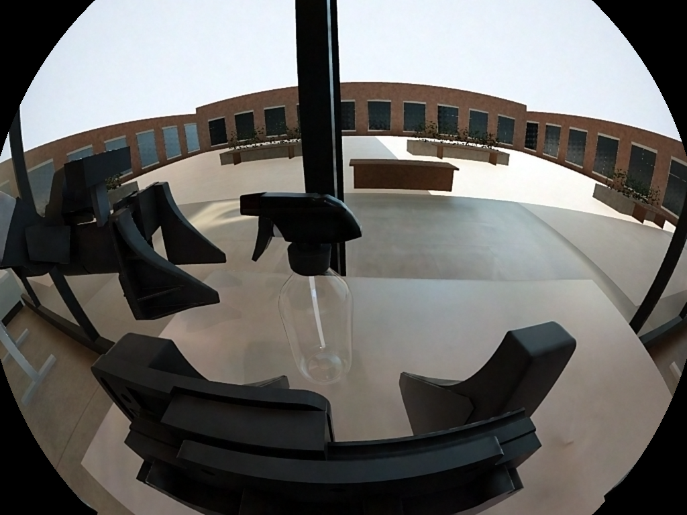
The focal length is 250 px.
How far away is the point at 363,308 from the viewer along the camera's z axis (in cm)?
33.6

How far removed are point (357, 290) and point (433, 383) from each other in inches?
10.94

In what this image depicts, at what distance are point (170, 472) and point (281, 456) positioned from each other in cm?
2.4

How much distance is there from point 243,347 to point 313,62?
39.7 cm

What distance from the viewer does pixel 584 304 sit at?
28.6cm

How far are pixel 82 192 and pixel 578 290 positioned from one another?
0.765 m

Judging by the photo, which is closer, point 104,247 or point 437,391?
point 437,391

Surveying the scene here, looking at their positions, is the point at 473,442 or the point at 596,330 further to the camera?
the point at 596,330

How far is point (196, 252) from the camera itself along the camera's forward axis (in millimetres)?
256

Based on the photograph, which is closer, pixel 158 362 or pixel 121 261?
pixel 158 362

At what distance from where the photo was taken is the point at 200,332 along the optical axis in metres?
0.294

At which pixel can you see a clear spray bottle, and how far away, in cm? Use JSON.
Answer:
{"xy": [314, 300], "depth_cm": 17.6}

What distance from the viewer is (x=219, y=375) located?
0.778ft

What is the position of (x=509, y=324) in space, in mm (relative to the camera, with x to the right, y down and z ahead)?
(233, 95, 283)

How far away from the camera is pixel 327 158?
1.138 ft

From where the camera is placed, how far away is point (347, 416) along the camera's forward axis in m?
0.202

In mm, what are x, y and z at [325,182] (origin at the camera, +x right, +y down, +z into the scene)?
(-28, -116, 366)

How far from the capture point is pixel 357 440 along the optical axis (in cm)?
18.0
